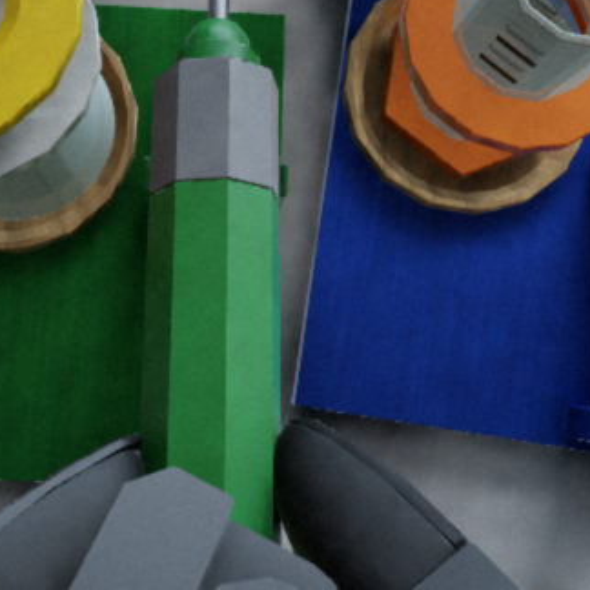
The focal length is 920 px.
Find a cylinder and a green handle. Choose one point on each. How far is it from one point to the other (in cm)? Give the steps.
Cylinder: pixel (516, 88), depth ≈ 14.5 cm
Green handle: pixel (233, 117), depth ≈ 13.8 cm
Gap in the image plane ≈ 4.4 cm
Depth gap = 14.5 − 13.8 = 0.7 cm
Straight-line distance = √(gap in the image plane² + depth gap²) = √(4.4² + 0.7²) = 4.5 cm
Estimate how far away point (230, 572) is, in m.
0.062
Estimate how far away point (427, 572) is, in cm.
10.7
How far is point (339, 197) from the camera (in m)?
0.180
